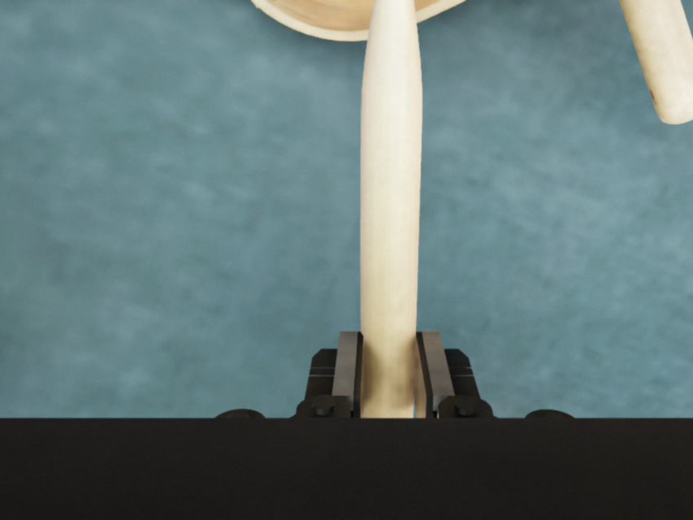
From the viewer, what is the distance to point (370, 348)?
0.20 m

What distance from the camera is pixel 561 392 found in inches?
12.65

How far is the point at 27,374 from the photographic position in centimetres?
32.7

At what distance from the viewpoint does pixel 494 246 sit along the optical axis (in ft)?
0.98

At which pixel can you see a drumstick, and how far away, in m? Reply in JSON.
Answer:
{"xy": [395, 278], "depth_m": 0.186}

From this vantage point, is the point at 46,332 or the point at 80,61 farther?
the point at 46,332

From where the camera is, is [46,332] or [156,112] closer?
[156,112]

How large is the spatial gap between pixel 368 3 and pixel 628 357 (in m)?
0.19

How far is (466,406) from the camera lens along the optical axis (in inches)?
6.20

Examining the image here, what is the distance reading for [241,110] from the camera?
283 mm

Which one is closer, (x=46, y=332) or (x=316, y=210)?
(x=316, y=210)

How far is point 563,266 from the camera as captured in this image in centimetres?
30.1

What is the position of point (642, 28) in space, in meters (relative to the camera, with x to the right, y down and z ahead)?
(0.084, -0.066, 0.203)

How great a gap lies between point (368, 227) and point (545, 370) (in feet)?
0.55

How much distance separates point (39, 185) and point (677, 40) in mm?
239

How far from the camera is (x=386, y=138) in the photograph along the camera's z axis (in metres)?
0.17

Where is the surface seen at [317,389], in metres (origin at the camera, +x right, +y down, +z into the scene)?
(-0.007, 0.032, 0.178)

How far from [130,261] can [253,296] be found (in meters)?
0.05
